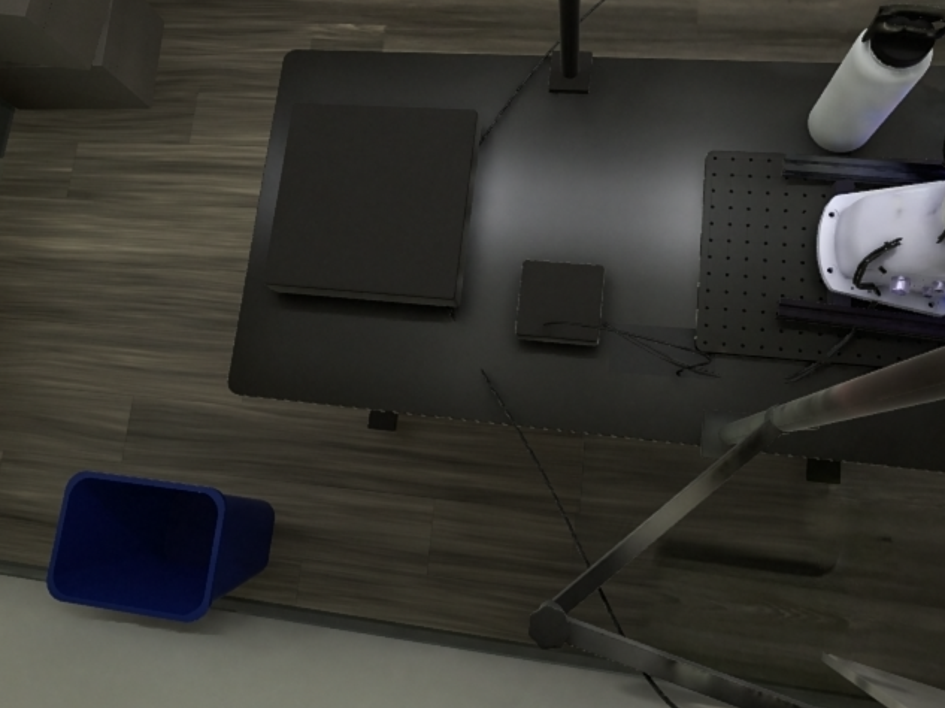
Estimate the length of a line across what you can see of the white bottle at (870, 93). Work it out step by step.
True size ≈ 8.8 cm
Opposite edges: (836, 70), (893, 108)
Size in pixels = √((893 - 836)² + (108 - 70)²) = 69 px
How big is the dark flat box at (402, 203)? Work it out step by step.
True size ≈ 30.5 cm
Opposite edges: (277, 192), (471, 209)
Size in pixels = √((471 - 277)² + (209 - 192)²) = 195 px
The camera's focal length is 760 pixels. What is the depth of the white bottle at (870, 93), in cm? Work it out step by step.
Depth = focal length · true size / size in pixels = 760 · 8.8 / 69 = 96.9 cm
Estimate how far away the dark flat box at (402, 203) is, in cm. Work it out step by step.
Depth = focal length · true size / size in pixels = 760 · 30.5 / 195 = 118.9 cm
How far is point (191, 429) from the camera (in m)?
2.019
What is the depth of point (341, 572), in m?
1.886
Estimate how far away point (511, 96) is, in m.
1.205
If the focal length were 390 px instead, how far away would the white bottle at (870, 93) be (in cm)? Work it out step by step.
Depth = focal length · true size / size in pixels = 390 · 8.8 / 69 = 49.7 cm
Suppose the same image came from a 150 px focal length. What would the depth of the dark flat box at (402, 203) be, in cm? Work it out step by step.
Depth = focal length · true size / size in pixels = 150 · 30.5 / 195 = 23.5 cm
